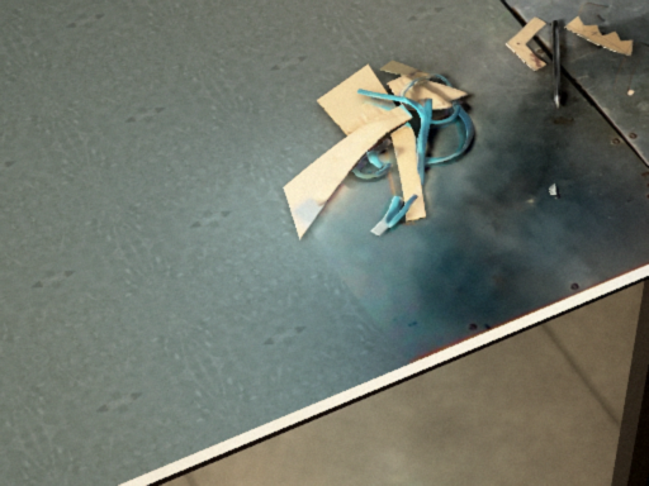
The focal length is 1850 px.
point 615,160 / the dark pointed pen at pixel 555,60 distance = 0.16 m
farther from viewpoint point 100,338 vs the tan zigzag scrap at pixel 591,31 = the tan zigzag scrap at pixel 591,31
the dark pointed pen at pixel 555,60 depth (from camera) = 2.10 m
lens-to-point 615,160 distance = 2.01 m
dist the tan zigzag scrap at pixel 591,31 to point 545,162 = 0.22 m
